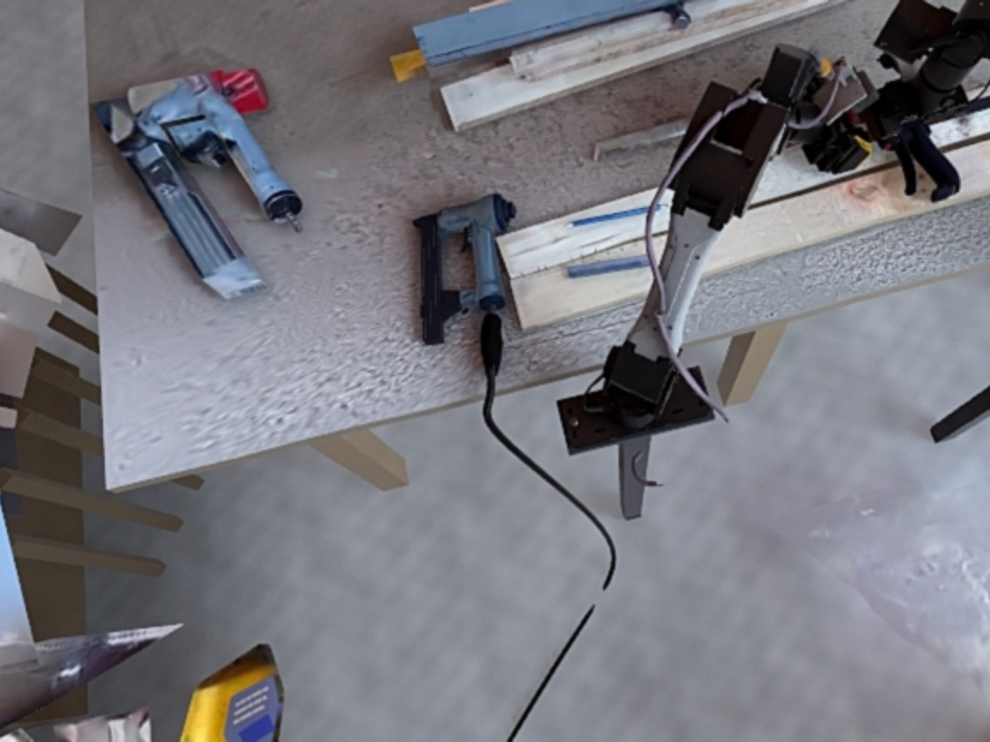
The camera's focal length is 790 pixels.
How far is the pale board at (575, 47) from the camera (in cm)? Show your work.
Physical size ≈ 26.4 cm
Edges: (512, 65), (668, 22)
Size in the image = √((668 - 512)² + (65 - 22)²) = 162 px
Distance from the camera = focal length × physical size / size in the image = 790 × 26.4 / 162 = 128.7 cm
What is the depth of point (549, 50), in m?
1.276
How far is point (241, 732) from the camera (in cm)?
162.8
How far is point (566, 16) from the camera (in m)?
1.260
